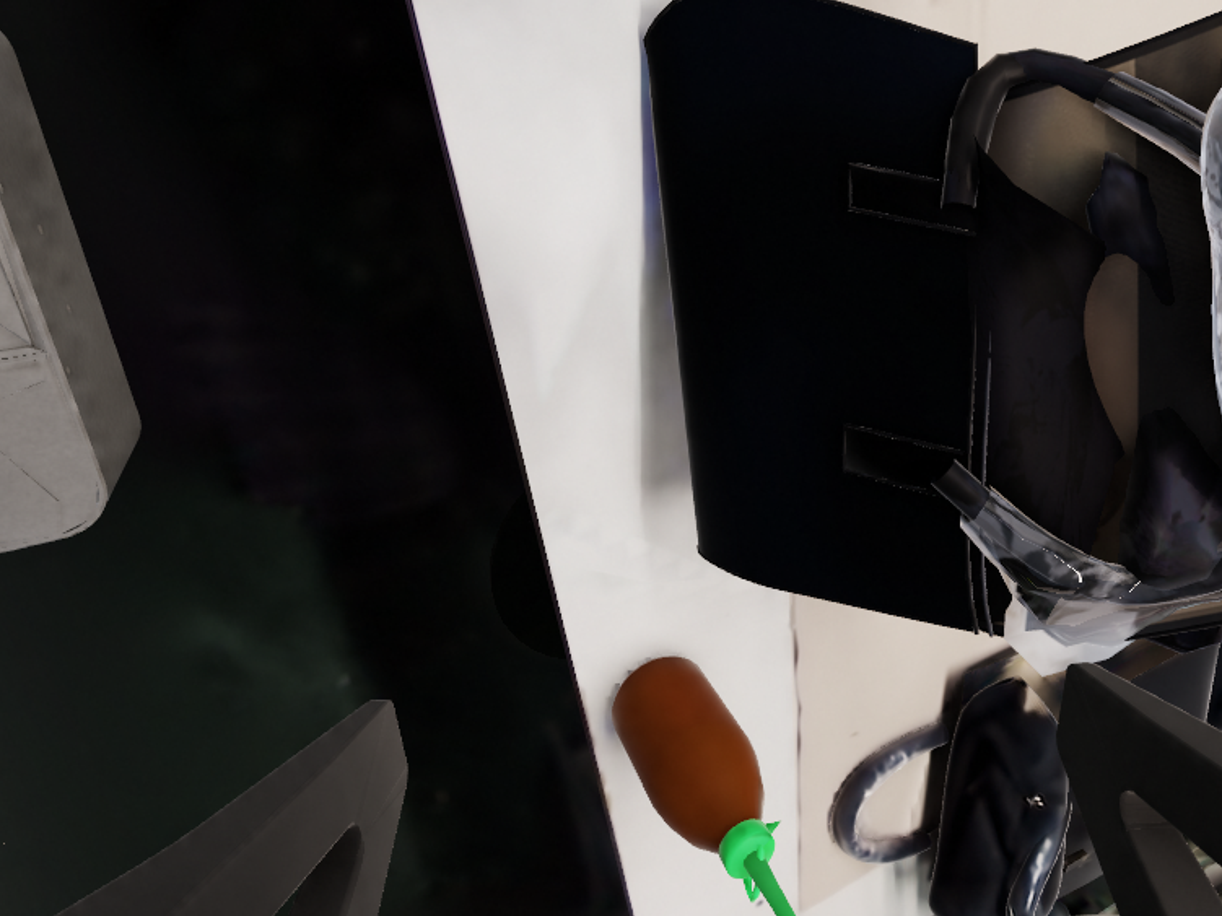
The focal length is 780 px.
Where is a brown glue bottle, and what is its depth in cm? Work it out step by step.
Pixel: (703, 772)
Edges: (631, 672), (737, 824)
Apparent span = sqrt((737 - 631)^2 + (824 - 672)^2) = 185 px
Physical span: about 10.2 cm
Depth = focal length * physical span / apparent span = 780 * 10.2 / 185 = 43.0 cm
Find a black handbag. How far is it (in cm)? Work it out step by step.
Pixel: (962, 249)
Edges: (991, 57), (1056, 671)
Apparent span = sqrt((1056 - 991)^2 + (671 - 57)^2) = 617 px
Physical span: about 22.7 cm
Depth = focal length * physical span / apparent span = 780 * 22.7 / 617 = 28.7 cm
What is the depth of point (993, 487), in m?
0.277
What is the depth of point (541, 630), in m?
1.307
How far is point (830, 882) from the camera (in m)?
0.607
